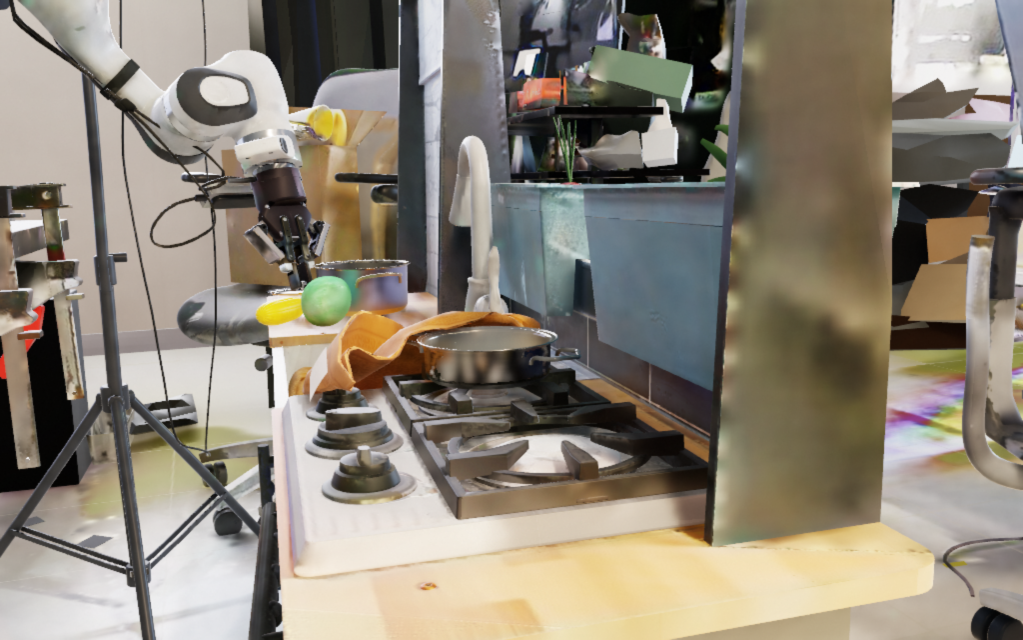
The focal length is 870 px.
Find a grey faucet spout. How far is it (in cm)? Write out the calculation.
Pixel: (467, 208)
Edge pixels: (466, 138), (473, 278)
Size in pixels = sqrt((473 - 466)**2 + (278 - 138)**2) = 140 px
Real size ~ 14.5 cm
Distance from the camera = focal length * real size / size in pixels = 870 * 14.5 / 140 = 90.1 cm
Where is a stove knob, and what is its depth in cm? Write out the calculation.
Pixel: (382, 476)
Edge pixels: (334, 469), (396, 469)
Size in pixels = 396 - 334 = 62 px
Real size ~ 3.3 cm
Distance from the camera = focal length * real size / size in pixels = 870 * 3.3 / 62 = 46.3 cm
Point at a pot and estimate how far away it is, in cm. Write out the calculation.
Pixel: (518, 363)
Edge pixels: (424, 358), (579, 358)
Size in pixels = 579 - 424 = 155 px
Real size ~ 10.7 cm
Distance from the camera = focal length * real size / size in pixels = 870 * 10.7 / 155 = 60.1 cm
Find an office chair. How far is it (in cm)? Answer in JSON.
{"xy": [984, 381], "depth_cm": 105.1}
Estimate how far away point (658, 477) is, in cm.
44.4
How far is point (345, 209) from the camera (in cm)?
197.0
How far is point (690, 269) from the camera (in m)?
0.512
